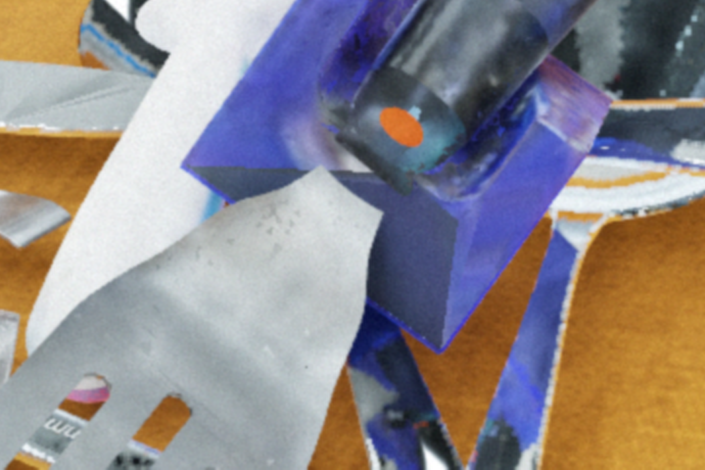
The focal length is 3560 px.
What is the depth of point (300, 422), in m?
0.511
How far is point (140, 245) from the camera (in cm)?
54.4
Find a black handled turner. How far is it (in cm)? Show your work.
Pixel: (412, 151)
Edge pixels: (243, 75), (499, 274)
Span in pixels = √((499 − 243)² + (274 − 75)²) = 324 px
Physical span ≈ 4.7 cm
Distance = focal length × physical span ÷ span in pixels = 3560 × 4.7 ÷ 324 = 51.6 cm
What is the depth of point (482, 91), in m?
0.530
